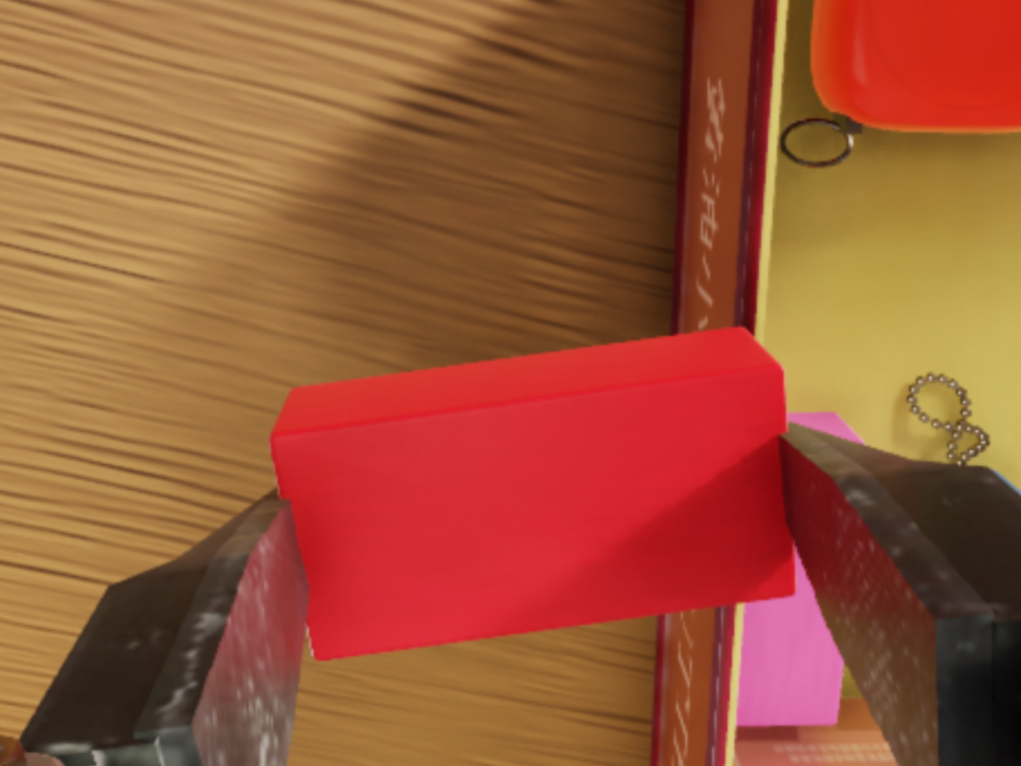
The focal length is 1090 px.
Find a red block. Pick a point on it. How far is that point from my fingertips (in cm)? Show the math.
Where the fingertips would meet: pixel (531, 471), depth: about 14.0 cm
Red block: pixel (623, 491), depth: about 12.7 cm
Forward = object depth - fingertip depth = 12.7 - 14.0 = -1.3 cm
Right of the fingertips: about 1.0 cm
Down from the fingertips: about 0.1 cm
Distance = sqrt(forward^2 + right^2 + down^2) = sqrt((-1.3)^2 + 1.0^2 + 0.1^2) = 1.6 cm
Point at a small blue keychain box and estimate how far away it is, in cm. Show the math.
Pixel: (952, 428)
Edges: (919, 376), (978, 452)
Apparent size = sqrt((978 - 919)^2 + (452 - 376)^2) = 96 px
Actual size: about 2.0 cm
Depth = focal length * actual size / apparent size = 1090 * 2.0 / 96 = 22.7 cm
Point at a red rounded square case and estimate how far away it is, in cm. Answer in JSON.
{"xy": [921, 16], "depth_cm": 17.5}
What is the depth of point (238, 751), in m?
0.089
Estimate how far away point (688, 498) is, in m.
0.128
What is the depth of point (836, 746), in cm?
21.8
